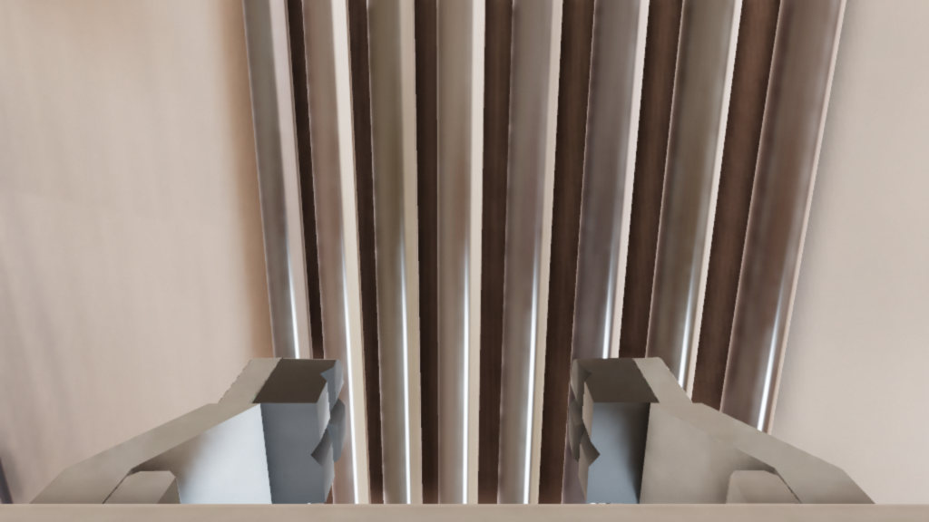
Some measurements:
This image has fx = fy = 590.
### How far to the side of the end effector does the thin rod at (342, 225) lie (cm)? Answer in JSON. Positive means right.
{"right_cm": -3}

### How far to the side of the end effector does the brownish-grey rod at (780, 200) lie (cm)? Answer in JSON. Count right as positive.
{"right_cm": 6}

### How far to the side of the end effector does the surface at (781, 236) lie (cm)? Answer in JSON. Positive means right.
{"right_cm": 6}

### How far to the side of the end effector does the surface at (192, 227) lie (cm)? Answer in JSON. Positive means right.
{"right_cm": -7}

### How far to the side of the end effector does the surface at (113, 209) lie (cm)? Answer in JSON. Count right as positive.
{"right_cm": -10}

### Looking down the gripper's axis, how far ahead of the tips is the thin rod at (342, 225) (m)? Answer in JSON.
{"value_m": 0.04}

